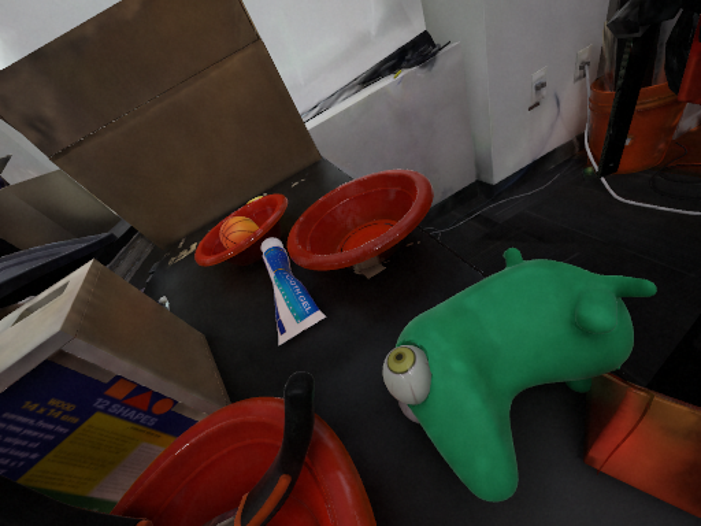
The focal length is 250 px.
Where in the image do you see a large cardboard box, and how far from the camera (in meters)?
(225,139), 0.592 meters

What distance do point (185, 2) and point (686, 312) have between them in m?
1.441

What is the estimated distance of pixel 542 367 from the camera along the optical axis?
117 millimetres

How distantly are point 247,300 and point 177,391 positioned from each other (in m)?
0.164

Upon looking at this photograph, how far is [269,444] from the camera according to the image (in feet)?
0.496

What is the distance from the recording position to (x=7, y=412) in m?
0.138

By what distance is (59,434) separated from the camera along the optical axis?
0.155 m

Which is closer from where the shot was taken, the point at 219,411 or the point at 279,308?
the point at 219,411

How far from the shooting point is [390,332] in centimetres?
21.1

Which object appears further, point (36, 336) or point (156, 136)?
point (156, 136)

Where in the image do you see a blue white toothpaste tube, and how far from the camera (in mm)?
(296,311), 257 mm

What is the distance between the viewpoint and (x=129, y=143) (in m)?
0.541

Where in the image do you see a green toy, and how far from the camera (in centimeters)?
[451,358], 11.4 centimeters

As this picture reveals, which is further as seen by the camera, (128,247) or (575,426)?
(128,247)

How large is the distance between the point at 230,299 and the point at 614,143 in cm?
48.2

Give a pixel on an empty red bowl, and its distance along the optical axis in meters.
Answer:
(363,195), 0.343 meters

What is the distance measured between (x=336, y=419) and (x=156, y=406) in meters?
0.135

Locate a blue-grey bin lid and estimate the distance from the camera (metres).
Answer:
(22, 274), 0.379 metres

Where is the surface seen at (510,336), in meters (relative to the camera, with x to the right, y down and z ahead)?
(0.078, 0.036, 0.122)

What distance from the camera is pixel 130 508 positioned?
0.142m

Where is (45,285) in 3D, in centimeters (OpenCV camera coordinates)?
(-56.4, 4.2, 46.0)

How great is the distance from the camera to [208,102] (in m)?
0.546
